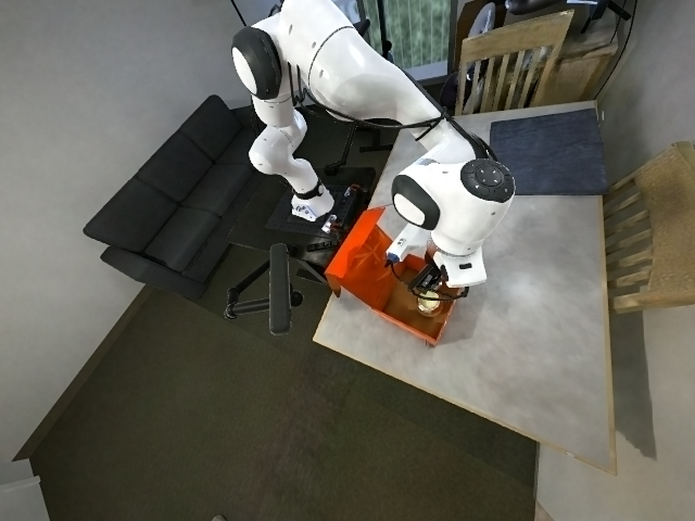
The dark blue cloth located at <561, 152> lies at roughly 29.8 inches from the camera.
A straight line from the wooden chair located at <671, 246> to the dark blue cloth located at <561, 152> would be 17.9 inches long.
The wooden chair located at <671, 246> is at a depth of 19.0 inches.
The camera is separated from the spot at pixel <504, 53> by 41.2 inches.
